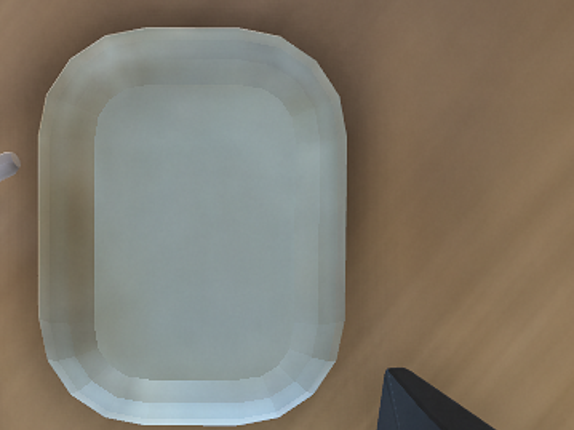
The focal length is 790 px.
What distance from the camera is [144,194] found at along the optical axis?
4.16 inches

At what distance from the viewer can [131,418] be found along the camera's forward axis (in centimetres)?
11.2

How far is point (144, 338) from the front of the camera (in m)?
0.108

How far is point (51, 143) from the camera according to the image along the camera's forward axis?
4.15 inches

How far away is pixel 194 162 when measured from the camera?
0.349ft

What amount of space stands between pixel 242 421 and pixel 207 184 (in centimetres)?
3.5

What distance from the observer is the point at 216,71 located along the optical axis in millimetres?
106

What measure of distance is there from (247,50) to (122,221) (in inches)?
1.14

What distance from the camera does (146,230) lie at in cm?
10.6

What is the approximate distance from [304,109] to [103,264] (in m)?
0.035

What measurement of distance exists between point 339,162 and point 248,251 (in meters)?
0.018

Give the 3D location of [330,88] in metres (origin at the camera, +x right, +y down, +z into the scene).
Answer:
(0.006, -0.018, 0.113)

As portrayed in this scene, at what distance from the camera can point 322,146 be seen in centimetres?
11.0

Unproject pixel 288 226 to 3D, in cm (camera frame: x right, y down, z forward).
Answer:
(0.0, 0.1, 10.9)
